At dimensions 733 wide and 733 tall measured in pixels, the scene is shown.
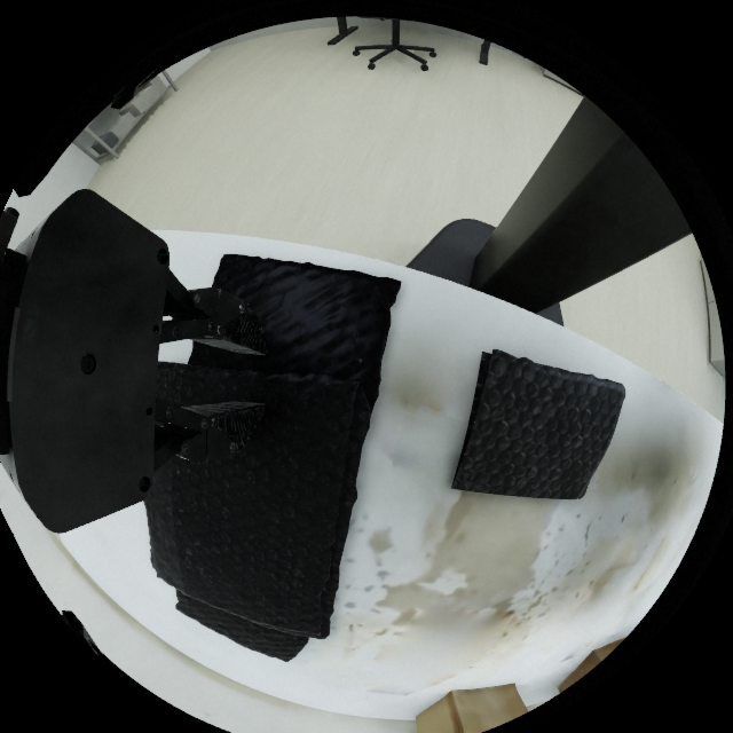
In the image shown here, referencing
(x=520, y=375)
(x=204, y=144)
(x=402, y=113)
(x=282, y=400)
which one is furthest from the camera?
(x=204, y=144)

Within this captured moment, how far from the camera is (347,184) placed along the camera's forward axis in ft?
3.223

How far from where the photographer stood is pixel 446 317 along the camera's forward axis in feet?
0.644

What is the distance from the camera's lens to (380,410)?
0.194 m

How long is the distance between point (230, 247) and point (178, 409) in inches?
7.06

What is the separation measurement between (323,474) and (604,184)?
37.0cm

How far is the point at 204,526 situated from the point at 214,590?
3.31 inches

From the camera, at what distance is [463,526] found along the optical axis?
185mm

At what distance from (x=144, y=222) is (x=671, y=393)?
6.771 feet

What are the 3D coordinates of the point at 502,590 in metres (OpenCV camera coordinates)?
(0.130, 0.215, 0.176)

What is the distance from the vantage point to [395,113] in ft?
3.317

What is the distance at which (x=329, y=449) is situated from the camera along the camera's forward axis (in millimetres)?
184

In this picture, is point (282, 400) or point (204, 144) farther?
point (204, 144)

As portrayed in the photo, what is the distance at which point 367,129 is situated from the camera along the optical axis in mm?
1008

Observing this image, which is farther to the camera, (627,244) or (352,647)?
(627,244)

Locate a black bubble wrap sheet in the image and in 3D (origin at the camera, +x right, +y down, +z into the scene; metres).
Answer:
(576, 418), at (0.157, 0.039, 0.159)

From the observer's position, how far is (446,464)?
190mm

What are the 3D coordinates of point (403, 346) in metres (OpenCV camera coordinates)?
(0.027, -0.015, 0.197)
